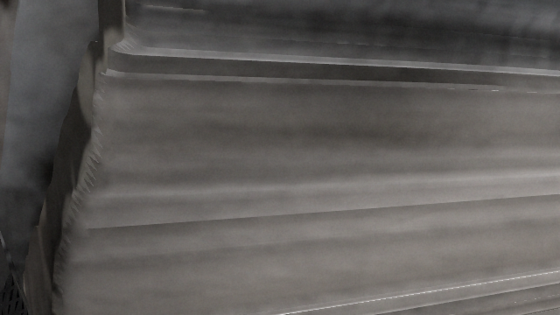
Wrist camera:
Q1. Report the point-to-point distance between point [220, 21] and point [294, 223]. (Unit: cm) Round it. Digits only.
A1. 6

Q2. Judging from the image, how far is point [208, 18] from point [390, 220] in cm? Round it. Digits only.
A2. 8

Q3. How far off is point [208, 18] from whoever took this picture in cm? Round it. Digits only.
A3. 9

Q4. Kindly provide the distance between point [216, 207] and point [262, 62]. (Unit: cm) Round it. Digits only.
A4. 3

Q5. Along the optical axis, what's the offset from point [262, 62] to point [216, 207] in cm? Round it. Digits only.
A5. 2

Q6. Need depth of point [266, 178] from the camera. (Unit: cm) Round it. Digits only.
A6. 12

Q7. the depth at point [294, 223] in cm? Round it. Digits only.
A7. 14

